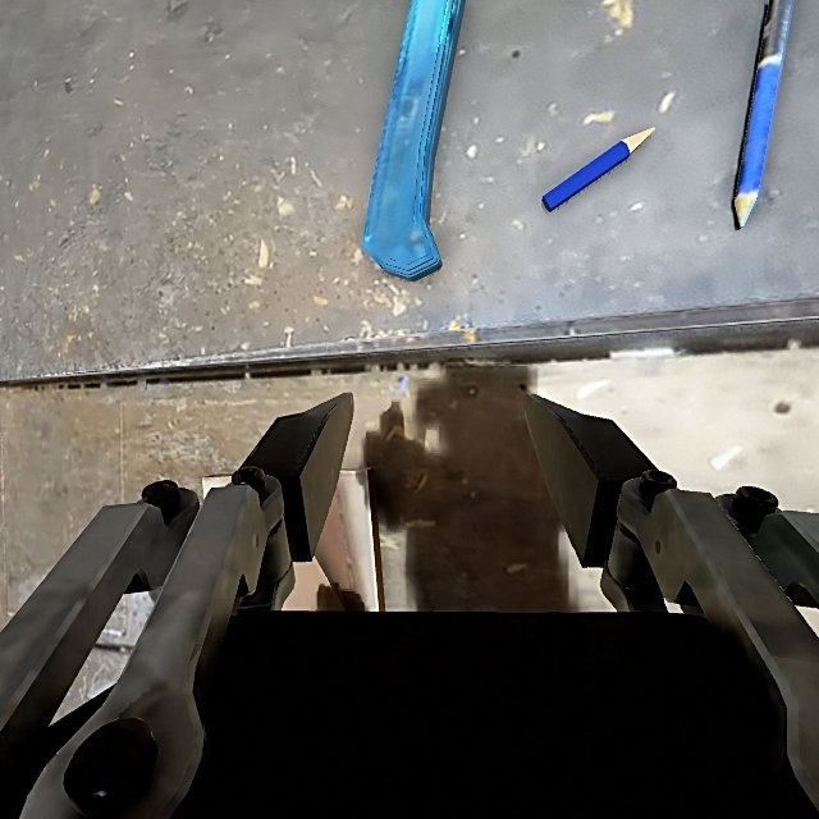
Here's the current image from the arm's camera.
Query: How far to the side of the end effector does the short blue pencil @ (625, 152) lie?
Result: Right: 0.081m.
Query: Robot, how far forward along the gripper's axis is the short blue pencil @ (625, 152) from your fingertips?
Result: 0.091m.
Query: left or right for the blue utility knife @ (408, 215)
Result: Left.
Query: tcp to the blue utility knife along the approach axis, how far
Result: 0.094m.
Query: gripper has to go left to reach the blue pencil @ (763, 87)?
Result: No.
Query: How far back from the lens is the blue pencil @ (763, 87)?
Result: 0.172m.
Query: How far do I shift left or right to line up with the surface at (357, 172)?
Result: Left: 0.040m.
